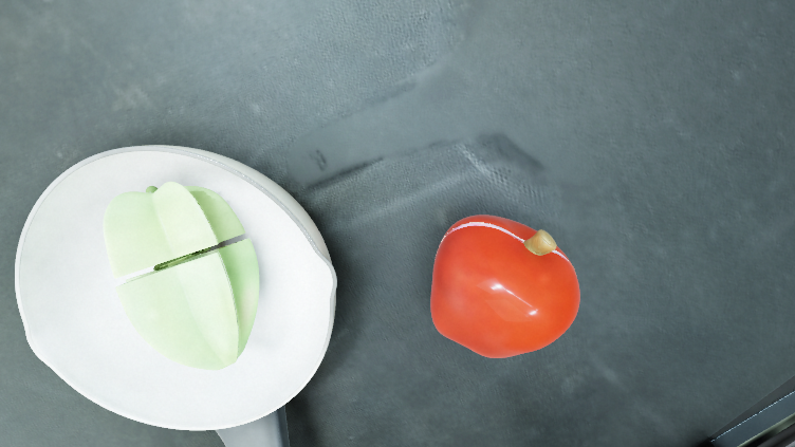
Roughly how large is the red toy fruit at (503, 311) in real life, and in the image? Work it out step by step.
True size ≈ 4.6 cm
Edges: (498, 358), (512, 233)
Apparent size = √((512 - 498)² + (358 - 233)²) = 126 px
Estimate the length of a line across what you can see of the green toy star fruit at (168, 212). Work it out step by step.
True size ≈ 3.0 cm
Edges: (162, 185), (181, 261)
Apparent size = √((181 - 162)² + (261 - 185)²) = 78 px
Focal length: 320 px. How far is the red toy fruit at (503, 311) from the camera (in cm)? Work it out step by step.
Depth = focal length × true size / apparent size = 320 × 4.6 / 126 = 11.7 cm
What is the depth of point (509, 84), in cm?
13.7
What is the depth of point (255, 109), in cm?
13.7
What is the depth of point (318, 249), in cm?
11.5
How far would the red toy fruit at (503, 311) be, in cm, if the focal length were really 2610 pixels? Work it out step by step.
Depth = focal length × true size / apparent size = 2610 × 4.6 / 126 = 95.3 cm
